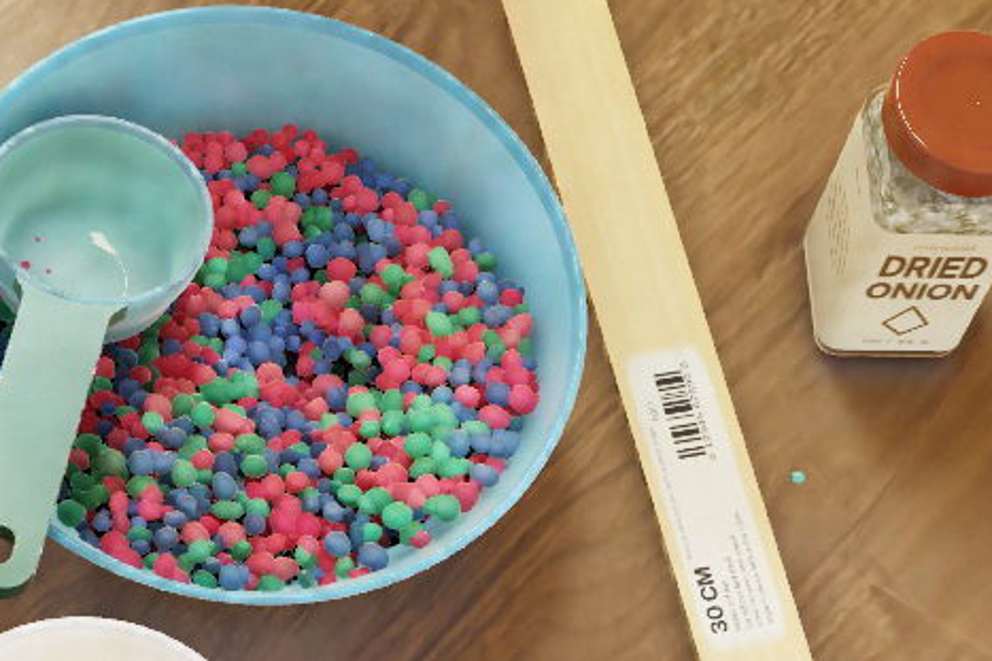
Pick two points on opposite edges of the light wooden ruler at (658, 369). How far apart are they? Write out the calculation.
Actual size ≈ 3.1 cm
Edges: (614, 383), (715, 352)
Apparent size = √((715 - 614)² + (383 - 352)²) = 106 px
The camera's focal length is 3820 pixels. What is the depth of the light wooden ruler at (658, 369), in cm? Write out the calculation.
Depth = focal length · actual size / apparent size = 3820 · 3.1 / 106 = 111.7 cm
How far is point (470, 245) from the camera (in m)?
1.030
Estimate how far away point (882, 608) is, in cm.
104.9
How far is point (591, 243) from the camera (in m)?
1.080
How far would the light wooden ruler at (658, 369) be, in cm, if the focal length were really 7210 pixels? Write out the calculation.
Depth = focal length · actual size / apparent size = 7210 · 3.1 / 106 = 210.9 cm
